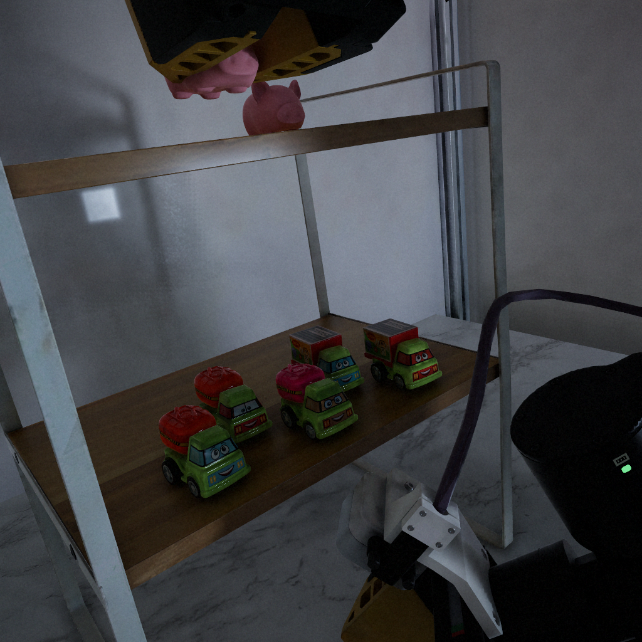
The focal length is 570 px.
Question: How long would a straight line from pixel (46, 302) to pixel (178, 614) be in mm? Digits only.
Answer: 344

Question: Let me know the depth of pixel (178, 614). Use mm. Digits only.
Answer: 430

Question: Give the 3D distance separating pixel (365, 479) and pixel (111, 382). Use mm. Digits only.
Answer: 456

Question: camera to pixel (46, 302) distance pls
Use mm. Digits only.
Answer: 596

Question: When you look at this picture and think about how far things are from the camera, which would you say is nearer, pixel (530, 257) or pixel (208, 476)?
Answer: pixel (208, 476)

Question: What is the depth value of pixel (111, 382) in mm? Digits only.
Answer: 656

